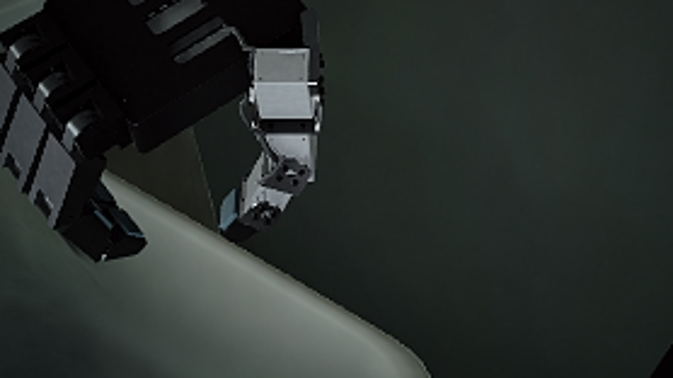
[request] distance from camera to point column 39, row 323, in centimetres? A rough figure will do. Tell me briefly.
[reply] The depth of point column 39, row 323 is 228 centimetres.
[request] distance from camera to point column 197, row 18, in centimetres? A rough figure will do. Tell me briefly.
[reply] The depth of point column 197, row 18 is 129 centimetres.
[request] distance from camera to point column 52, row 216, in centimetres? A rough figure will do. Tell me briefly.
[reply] The depth of point column 52, row 216 is 130 centimetres.
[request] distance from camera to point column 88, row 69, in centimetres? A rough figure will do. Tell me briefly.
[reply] The depth of point column 88, row 69 is 128 centimetres.
